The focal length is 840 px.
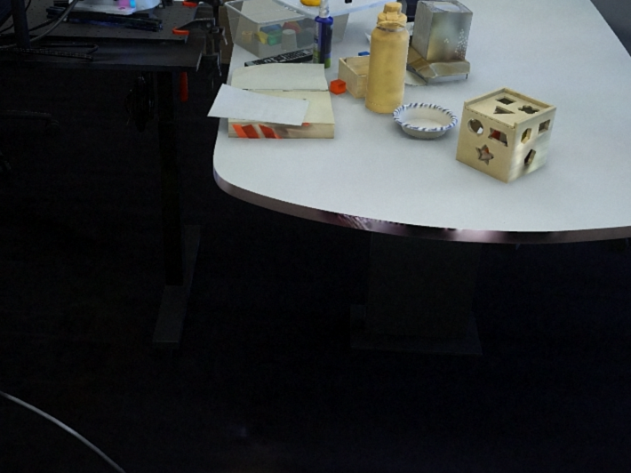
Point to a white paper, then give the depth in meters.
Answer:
(265, 111), 1.935 meters

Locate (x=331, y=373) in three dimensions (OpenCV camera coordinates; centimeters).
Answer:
(4.3, 38.3, 237.3)

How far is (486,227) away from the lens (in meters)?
1.638

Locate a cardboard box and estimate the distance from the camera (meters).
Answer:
(438, 68), 2.196 meters

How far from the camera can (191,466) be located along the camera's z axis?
81.57 inches

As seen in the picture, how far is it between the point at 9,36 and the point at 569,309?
5.970 feet

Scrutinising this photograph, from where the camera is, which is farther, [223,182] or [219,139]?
[219,139]

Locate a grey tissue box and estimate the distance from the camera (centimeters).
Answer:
[444, 17], 217.1 centimeters

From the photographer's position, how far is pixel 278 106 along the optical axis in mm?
1963

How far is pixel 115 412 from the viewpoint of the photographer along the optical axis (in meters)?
2.209

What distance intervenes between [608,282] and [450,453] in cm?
98.7

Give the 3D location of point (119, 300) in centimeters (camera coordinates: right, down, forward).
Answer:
(-60.8, 20.0, 260.1)

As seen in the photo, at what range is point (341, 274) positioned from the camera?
277.4 centimetres

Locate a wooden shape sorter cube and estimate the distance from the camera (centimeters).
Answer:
[514, 106], 180.7 centimeters

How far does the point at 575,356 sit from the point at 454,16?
3.427 feet

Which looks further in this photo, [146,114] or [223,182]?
[146,114]

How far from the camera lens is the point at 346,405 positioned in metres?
2.272

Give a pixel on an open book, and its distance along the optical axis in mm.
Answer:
(305, 76), 2130 mm

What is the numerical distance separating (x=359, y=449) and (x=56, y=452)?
0.754 m

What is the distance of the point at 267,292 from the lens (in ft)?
8.775

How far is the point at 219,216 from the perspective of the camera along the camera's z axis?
9.974ft

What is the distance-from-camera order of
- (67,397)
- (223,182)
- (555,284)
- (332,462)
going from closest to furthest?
(223,182)
(332,462)
(67,397)
(555,284)

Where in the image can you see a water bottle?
[379,89]
